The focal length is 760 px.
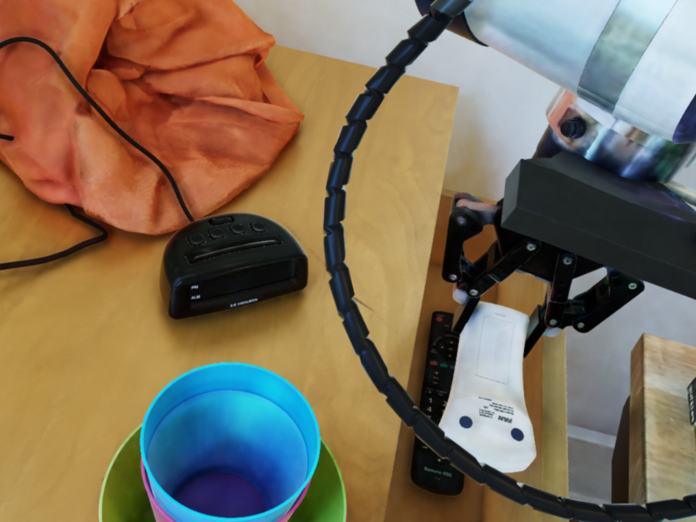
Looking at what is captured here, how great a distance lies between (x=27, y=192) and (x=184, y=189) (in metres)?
0.120

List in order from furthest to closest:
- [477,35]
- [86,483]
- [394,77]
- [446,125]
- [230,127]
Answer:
[446,125] > [230,127] > [86,483] > [477,35] > [394,77]

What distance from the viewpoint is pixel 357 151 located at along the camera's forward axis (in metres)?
0.688

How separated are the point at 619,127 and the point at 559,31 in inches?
4.47

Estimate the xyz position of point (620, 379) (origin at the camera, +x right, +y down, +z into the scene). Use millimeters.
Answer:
(408, 177, 1139)

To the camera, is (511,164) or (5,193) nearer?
(5,193)

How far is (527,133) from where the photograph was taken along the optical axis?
89.0 cm

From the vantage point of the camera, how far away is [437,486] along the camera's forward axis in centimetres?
68.3

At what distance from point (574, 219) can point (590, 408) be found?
88.9cm

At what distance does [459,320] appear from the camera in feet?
1.829

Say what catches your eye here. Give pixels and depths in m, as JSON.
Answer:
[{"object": "black desk clock", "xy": [238, 255], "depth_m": 0.513}, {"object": "black power cord", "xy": [187, 213], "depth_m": 0.580}]

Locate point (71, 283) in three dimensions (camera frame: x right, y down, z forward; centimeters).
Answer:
(-19.2, 1.6, 53.0)

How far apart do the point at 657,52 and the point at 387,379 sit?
18.0cm

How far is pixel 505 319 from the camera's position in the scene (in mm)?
557

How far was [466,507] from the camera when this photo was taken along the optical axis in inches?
27.34

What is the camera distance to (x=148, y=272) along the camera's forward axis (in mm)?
548

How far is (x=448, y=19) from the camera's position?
0.316m

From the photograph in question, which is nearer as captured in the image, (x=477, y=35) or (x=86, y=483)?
(x=477, y=35)
